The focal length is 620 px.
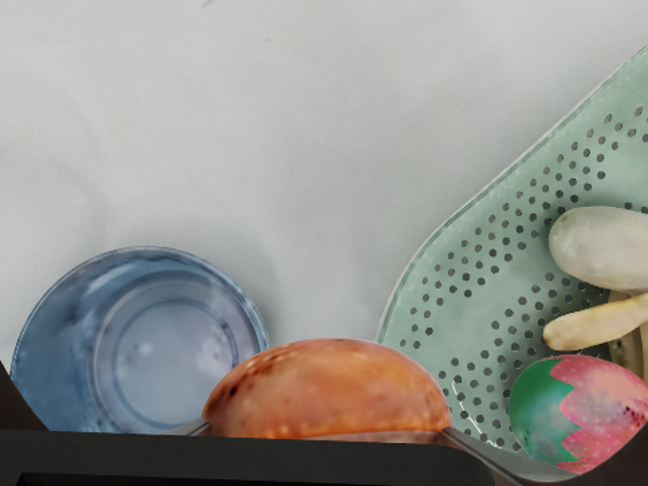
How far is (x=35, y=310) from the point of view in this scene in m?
0.265

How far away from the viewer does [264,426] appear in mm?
129

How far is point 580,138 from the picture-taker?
302 millimetres

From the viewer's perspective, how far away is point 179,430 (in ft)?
0.413

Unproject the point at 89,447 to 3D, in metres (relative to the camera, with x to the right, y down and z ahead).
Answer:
(-0.015, 0.012, 0.040)

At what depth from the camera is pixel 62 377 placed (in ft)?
0.967

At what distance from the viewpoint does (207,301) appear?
318 mm

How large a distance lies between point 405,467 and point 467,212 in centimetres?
24.3

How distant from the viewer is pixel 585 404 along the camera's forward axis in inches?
10.42

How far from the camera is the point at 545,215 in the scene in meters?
0.315

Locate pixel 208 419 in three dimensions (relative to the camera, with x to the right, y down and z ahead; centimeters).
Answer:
(-2.5, 3.8, 14.0)

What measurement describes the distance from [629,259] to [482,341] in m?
0.079

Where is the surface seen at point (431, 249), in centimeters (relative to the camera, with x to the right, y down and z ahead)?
(4.6, 0.2, 27.3)

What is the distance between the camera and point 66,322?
288mm
